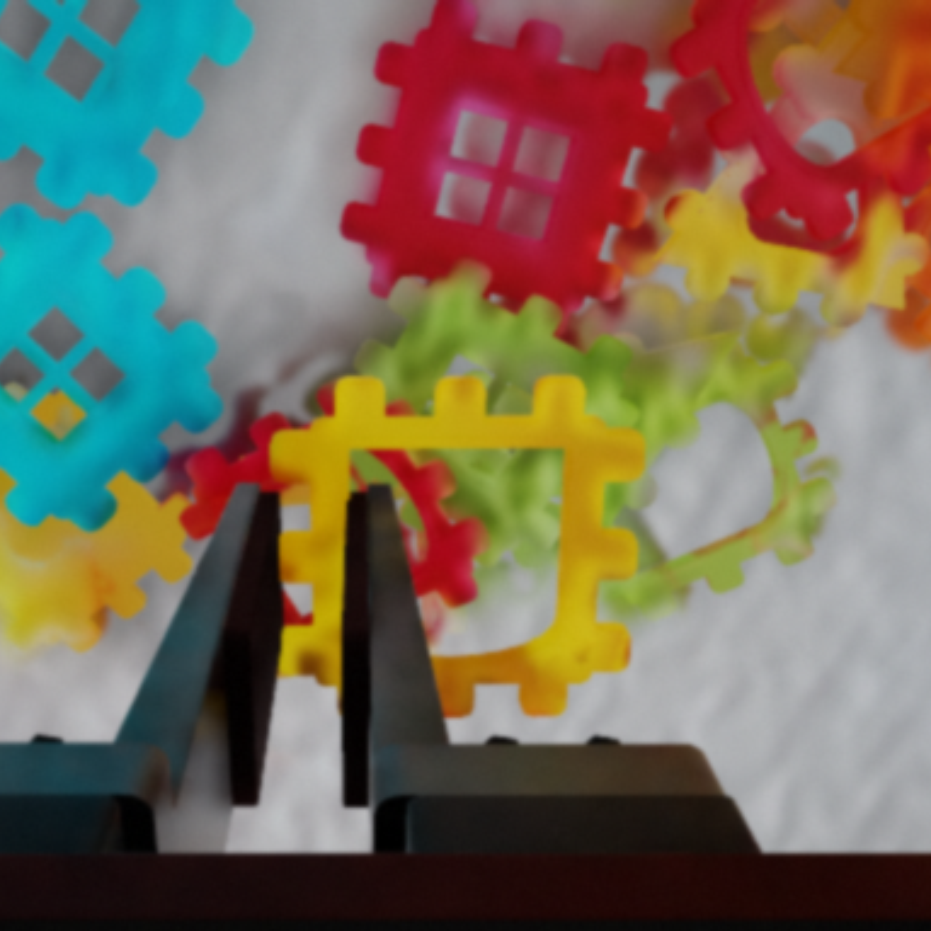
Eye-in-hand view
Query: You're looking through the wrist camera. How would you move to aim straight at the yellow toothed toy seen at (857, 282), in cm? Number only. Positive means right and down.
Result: [+10.0, -3.3]
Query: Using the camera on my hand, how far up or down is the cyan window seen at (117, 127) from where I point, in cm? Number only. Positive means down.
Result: -6.1
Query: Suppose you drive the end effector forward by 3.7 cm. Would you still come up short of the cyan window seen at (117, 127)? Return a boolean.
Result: true
